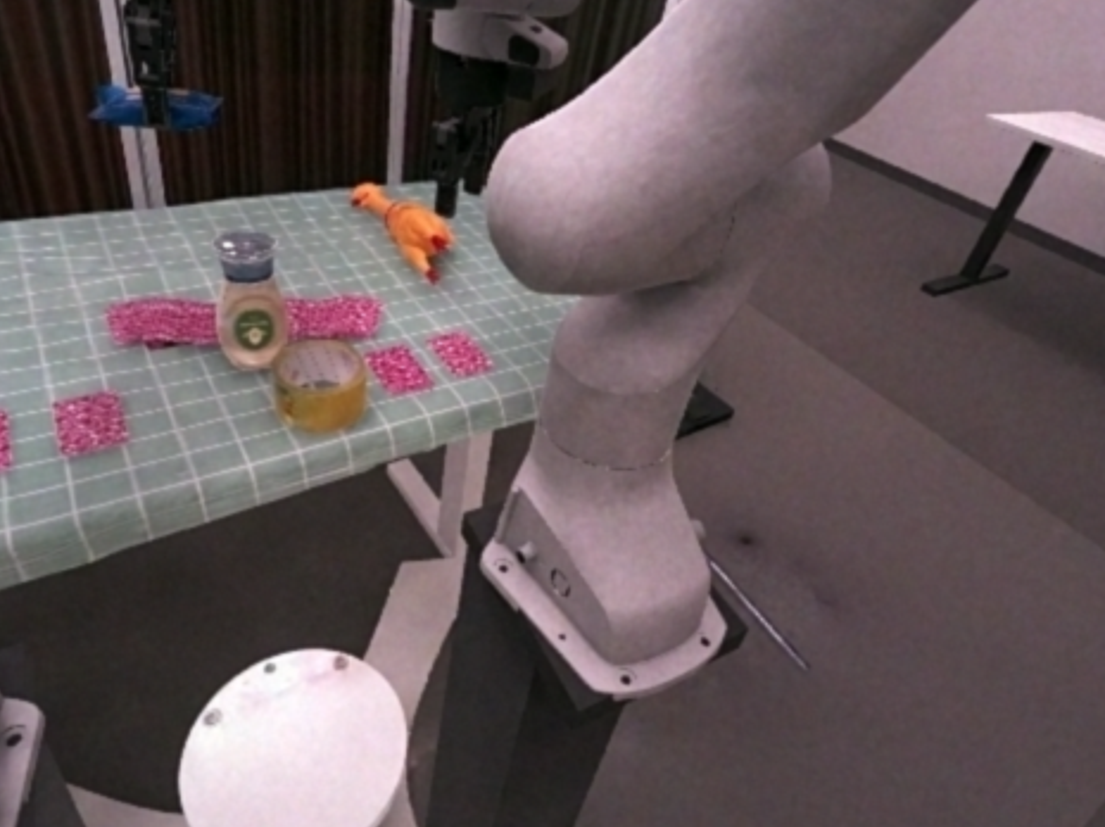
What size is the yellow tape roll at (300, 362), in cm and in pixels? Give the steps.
Real size ≈ 9.3 cm
Edge pixels: (270, 386), (365, 386)
Size in pixels = 365 - 270 = 95 px
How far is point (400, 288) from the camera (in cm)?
100.1
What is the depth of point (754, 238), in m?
0.45
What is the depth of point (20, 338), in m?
0.78
